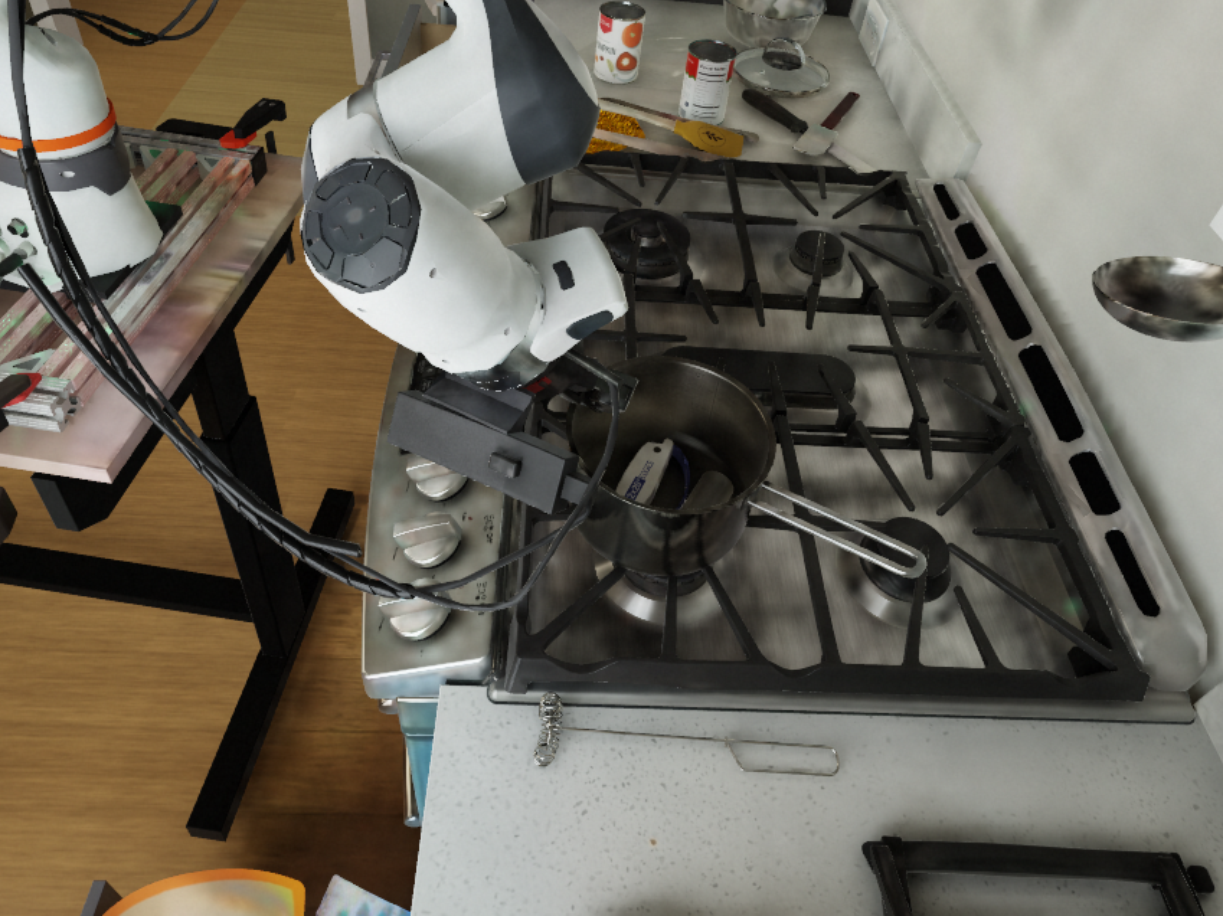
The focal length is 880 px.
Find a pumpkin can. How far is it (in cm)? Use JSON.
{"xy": [628, 36], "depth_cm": 142.3}
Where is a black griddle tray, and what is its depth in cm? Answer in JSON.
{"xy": [1161, 874], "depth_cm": 62.2}
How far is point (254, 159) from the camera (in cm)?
118.5
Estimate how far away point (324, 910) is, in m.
1.06
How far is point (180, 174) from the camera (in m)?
1.16
